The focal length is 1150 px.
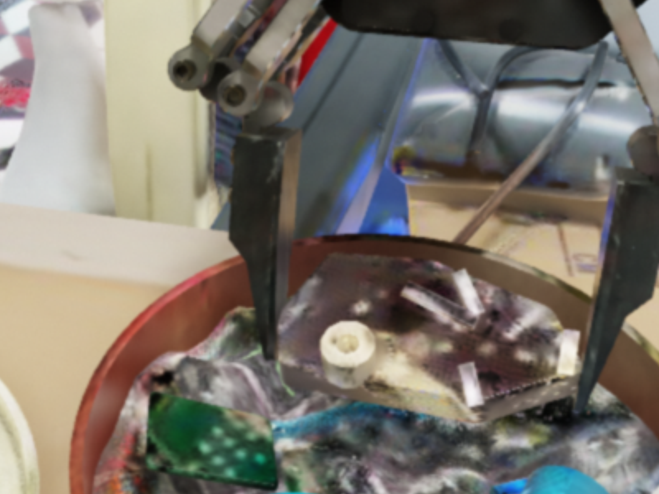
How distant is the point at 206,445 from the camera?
0.886ft

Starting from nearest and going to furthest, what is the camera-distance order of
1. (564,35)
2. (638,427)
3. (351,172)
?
(564,35)
(638,427)
(351,172)

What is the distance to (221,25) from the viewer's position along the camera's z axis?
26.3cm

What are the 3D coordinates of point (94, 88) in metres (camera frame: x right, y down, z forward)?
(-0.238, -0.161, 1.167)

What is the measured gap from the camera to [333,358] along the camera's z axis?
0.280 metres

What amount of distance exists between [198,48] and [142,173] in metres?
0.653

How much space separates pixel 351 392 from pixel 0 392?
0.101 metres

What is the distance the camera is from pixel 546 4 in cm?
25.4

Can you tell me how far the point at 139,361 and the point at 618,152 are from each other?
0.358 m

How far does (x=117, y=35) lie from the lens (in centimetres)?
83.9

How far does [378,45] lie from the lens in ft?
2.011

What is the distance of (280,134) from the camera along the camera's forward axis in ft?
0.938

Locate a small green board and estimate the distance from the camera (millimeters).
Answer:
(226, 456), 268 millimeters

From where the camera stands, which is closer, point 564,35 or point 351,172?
point 564,35

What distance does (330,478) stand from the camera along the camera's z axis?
0.279m

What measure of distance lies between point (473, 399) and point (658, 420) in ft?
0.189

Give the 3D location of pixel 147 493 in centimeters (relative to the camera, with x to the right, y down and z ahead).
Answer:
(-4.4, 6.0, 27.6)
